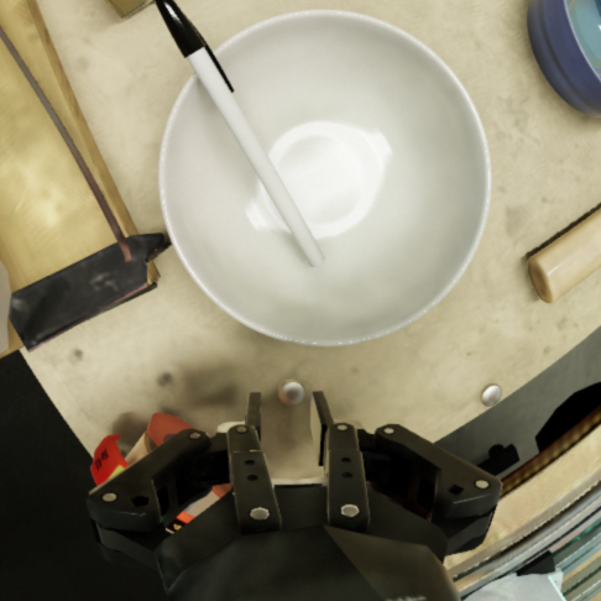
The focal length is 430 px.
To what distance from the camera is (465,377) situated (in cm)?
25.1

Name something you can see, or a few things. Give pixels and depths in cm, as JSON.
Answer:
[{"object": "black block", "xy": [43, 297], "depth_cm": 19.6}, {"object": "white pen", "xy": [234, 113], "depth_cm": 16.0}]

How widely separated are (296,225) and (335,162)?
0.04 metres

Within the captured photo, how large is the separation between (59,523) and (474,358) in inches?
66.91

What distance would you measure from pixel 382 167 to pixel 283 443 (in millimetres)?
166

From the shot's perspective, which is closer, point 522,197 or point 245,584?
point 245,584

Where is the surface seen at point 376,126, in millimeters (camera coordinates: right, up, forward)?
(40, 86, 205)

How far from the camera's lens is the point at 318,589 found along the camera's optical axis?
0.07m

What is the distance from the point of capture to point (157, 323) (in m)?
0.23

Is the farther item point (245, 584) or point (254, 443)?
point (254, 443)

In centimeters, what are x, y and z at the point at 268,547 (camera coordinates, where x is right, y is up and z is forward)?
(-0.5, -5.1, 7.9)

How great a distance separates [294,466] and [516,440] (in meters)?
1.39

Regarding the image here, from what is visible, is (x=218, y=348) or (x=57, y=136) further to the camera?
(x=218, y=348)

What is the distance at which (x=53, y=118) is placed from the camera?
170 millimetres

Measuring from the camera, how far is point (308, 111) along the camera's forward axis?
0.20m

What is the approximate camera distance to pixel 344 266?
8.57 inches

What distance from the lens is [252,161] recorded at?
0.17m

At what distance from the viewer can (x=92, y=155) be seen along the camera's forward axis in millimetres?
189
